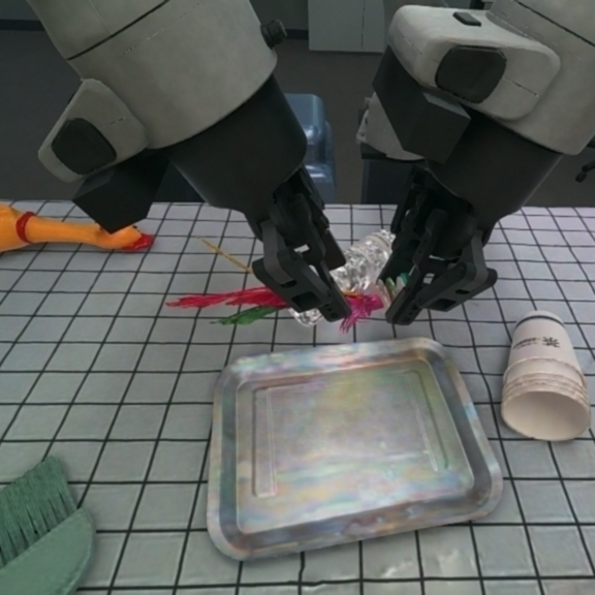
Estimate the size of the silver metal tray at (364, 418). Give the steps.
Actual span ~ 25.6 cm
Edges: (208, 465), (478, 415)
Apparent span = sqrt((478 - 208)**2 + (465 - 415)**2) = 275 px
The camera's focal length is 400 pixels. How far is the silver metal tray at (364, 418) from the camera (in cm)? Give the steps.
Distance from the camera = focal length * actual span / apparent span = 400 * 25.6 / 275 = 37.2 cm
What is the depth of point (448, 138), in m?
0.20
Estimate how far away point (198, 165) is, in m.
0.21
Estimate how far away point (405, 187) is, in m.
0.34
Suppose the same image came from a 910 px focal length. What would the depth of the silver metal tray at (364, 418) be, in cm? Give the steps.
Distance from the camera = focal length * actual span / apparent span = 910 * 25.6 / 275 = 84.7 cm
